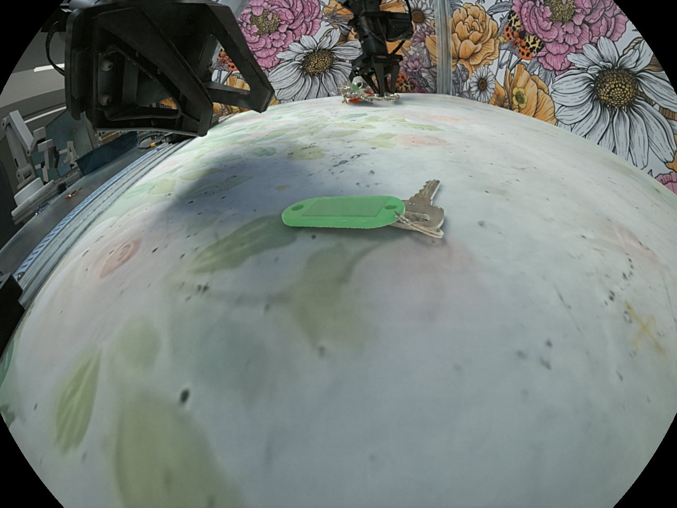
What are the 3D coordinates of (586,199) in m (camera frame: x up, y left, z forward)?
(0.034, -0.153, 0.104)

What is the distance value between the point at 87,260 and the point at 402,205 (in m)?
0.171

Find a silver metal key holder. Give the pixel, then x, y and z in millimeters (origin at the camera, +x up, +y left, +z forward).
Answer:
(355, 94), at (286, -30, 403)

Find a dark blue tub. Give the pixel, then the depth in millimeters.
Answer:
[115, 148], 507 millimeters

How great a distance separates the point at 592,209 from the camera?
0.312ft

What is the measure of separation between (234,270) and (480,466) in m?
0.087

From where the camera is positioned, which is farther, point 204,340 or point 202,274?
point 202,274

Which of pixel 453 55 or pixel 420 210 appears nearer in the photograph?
pixel 420 210

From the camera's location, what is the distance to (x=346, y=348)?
2.24 inches

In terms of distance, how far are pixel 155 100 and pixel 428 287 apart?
185mm

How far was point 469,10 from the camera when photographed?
464mm

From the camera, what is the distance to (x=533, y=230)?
84 millimetres

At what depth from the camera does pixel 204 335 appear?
6.2 cm

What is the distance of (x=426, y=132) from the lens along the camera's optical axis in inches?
8.47

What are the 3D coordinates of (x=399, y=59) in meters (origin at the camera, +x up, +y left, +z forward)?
(0.426, -0.132, 0.440)

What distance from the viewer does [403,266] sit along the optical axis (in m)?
0.076

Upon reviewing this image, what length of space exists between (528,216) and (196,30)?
0.668 feet

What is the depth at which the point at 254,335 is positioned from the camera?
0.061 m

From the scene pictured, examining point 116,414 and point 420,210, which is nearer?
point 116,414
